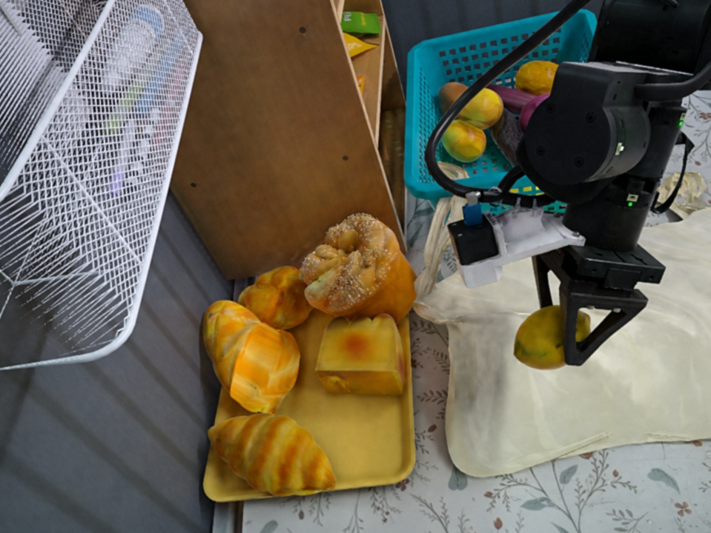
The distance between the camera and the white wire basket near x=135, y=305 comes out to 34.6 centimeters.
Measured from the camera, the striped bread roll near x=263, y=445 is 61.7 centimeters away.
The surface at x=298, y=11 lies at roughly 59.4 centimeters from the camera.
The real-world distance between the square golden bread near x=340, y=361 and the surface at x=298, y=11 is approximately 34.7 centimeters.
Along the camera's viewing axis, the seeded round brown bread near x=385, y=281 is 68.5 centimeters out.
Between the yellow fruit near x=542, y=352 and the square golden bread near x=340, y=361, the one that lies farther from the camera is the square golden bread.
The straight-line distance between the striped bread roll near x=263, y=445 and the yellow fruit near x=542, y=352 is 28.4 centimeters.
Between the surface at x=345, y=380 and the surface at x=133, y=525, the one closer to the camera is the surface at x=133, y=525.
